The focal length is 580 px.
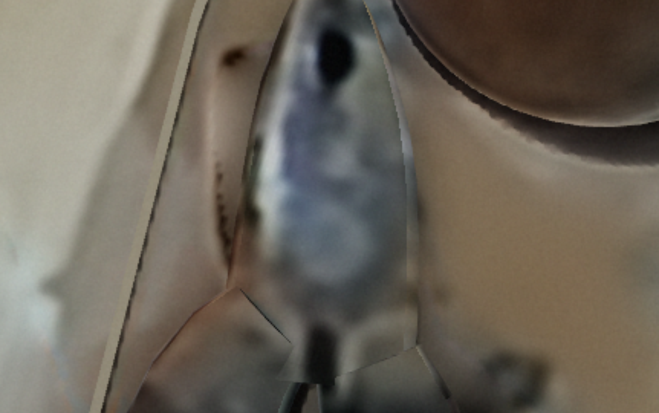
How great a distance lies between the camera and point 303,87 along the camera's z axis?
0.342 ft

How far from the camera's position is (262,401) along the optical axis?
94 mm

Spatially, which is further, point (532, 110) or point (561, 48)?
point (532, 110)

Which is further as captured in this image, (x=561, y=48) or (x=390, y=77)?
(x=390, y=77)

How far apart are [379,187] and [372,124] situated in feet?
0.037

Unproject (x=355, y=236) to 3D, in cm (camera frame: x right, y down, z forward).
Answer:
(0.4, 0.5, 9.9)

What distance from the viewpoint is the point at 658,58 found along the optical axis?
8.1cm

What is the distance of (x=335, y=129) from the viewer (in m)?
0.102

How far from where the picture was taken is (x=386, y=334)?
0.096m

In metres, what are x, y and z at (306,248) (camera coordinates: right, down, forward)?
(-0.004, 0.007, 0.099)

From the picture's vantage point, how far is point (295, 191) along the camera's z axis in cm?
10.1

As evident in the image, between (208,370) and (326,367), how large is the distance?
0.019 meters

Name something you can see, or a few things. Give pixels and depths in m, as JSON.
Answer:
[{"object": "brown jar", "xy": [494, 8], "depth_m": 0.086}]

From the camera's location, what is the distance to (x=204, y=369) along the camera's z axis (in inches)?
3.73

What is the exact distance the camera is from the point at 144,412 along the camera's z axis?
9.6 cm
